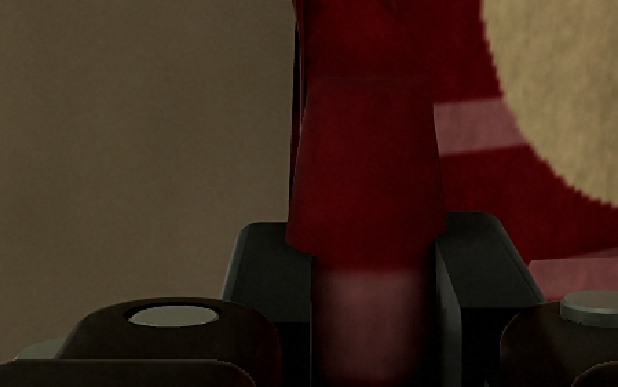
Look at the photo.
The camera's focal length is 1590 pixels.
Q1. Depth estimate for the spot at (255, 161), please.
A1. approx. 0.303 meters

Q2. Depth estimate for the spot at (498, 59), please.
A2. approx. 0.231 meters

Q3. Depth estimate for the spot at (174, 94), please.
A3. approx. 0.308 meters

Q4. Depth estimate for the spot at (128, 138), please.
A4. approx. 0.315 meters

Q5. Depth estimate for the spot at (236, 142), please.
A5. approx. 0.304 meters

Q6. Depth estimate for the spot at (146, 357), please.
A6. approx. 0.080 meters

